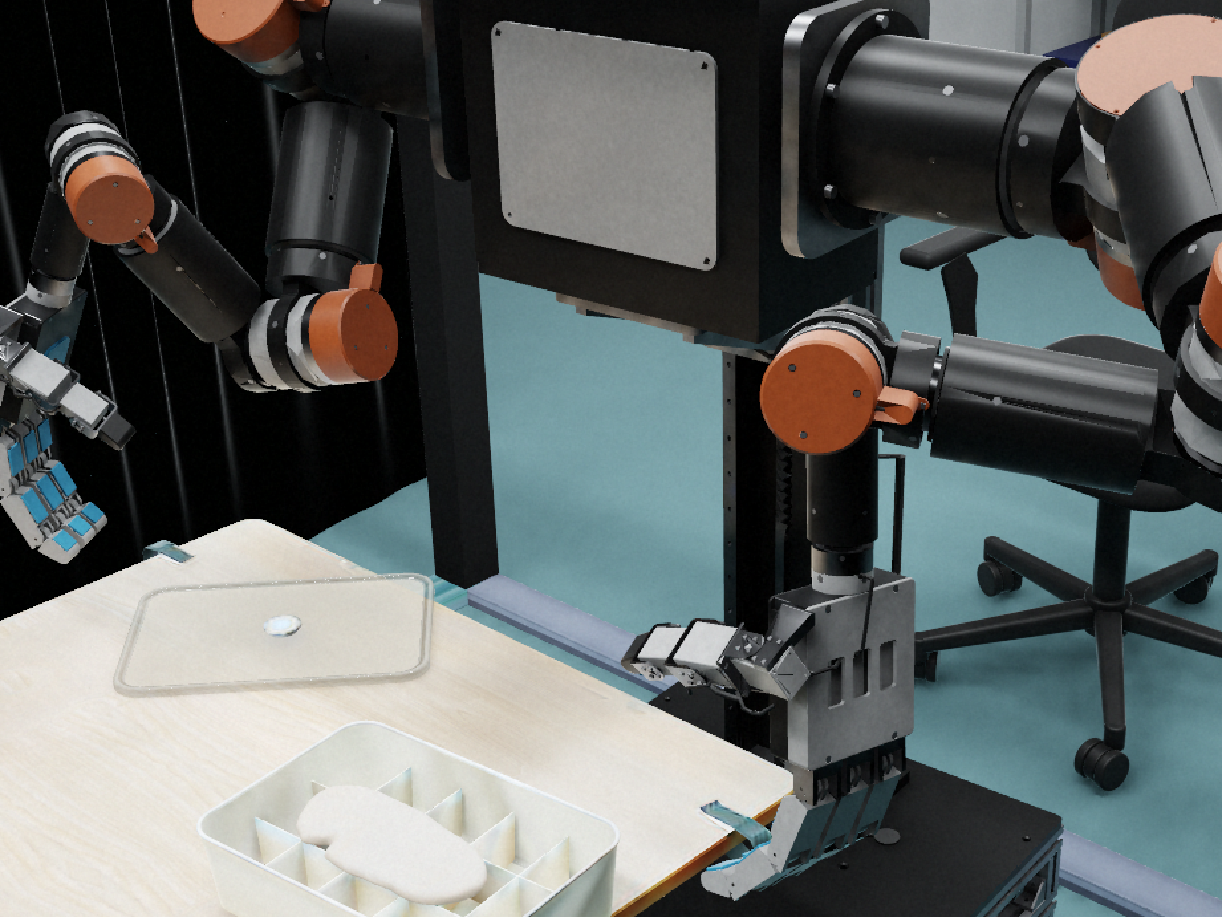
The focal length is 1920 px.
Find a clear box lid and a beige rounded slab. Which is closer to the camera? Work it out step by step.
Clear box lid: pixel (220, 637), depth ≈ 189.8 cm
Beige rounded slab: pixel (409, 869), depth ≈ 146.8 cm
Depths: 146.8 < 189.8
Closer to the camera: beige rounded slab
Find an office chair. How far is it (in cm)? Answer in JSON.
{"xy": [1100, 605], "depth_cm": 299.4}
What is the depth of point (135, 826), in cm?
163.4
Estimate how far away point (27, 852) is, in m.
1.603
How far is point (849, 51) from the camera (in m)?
1.436
